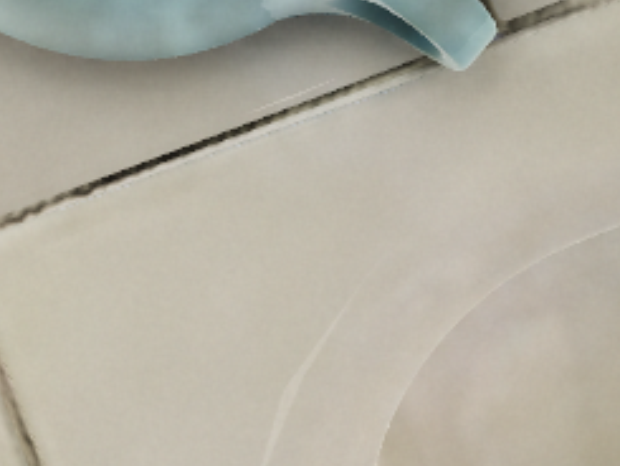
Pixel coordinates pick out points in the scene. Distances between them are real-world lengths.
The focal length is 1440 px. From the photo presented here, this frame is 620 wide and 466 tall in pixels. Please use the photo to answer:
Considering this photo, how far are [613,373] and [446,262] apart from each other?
0.692 ft

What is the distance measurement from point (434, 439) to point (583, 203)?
0.200 m

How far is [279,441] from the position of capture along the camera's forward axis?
0.238m

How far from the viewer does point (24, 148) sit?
0.237 metres

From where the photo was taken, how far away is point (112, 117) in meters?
0.237

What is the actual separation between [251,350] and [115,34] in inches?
2.26

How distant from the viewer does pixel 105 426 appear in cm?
23.7

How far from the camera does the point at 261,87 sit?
0.775 feet

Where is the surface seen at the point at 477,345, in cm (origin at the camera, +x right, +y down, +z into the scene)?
(4.9, 3.3, 43.2)

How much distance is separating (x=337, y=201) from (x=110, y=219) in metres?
0.037

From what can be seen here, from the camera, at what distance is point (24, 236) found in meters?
0.237

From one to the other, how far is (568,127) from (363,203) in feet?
0.116

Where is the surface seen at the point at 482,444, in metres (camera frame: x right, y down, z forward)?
(0.051, 0.062, 0.433)

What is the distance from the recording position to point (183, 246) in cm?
23.6

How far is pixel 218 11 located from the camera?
0.697 feet

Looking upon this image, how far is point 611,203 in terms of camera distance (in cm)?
24.0

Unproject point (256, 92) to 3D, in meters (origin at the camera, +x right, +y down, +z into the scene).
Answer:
(-0.009, -0.023, 0.236)
